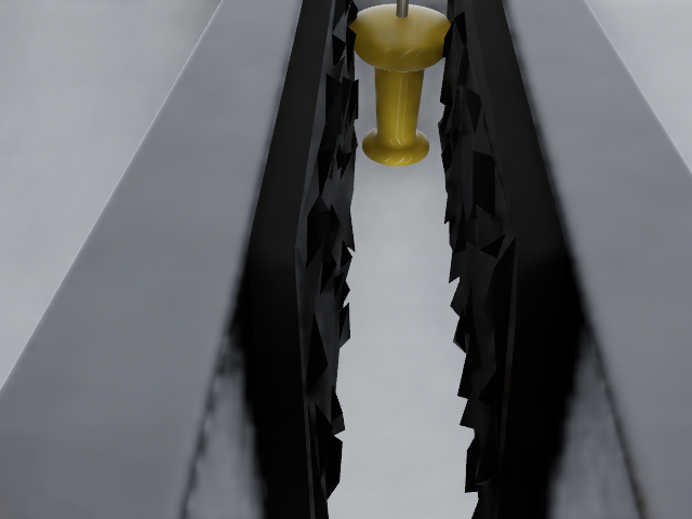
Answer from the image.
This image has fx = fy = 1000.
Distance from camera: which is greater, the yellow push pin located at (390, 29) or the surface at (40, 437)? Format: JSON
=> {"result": "yellow push pin located at (390, 29)"}
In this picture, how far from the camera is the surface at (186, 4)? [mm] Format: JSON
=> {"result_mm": 104}
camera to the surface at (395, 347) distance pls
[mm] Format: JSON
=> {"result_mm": 126}
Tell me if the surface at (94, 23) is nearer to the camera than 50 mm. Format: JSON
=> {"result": false}
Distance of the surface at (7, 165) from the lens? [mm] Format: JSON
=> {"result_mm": 118}
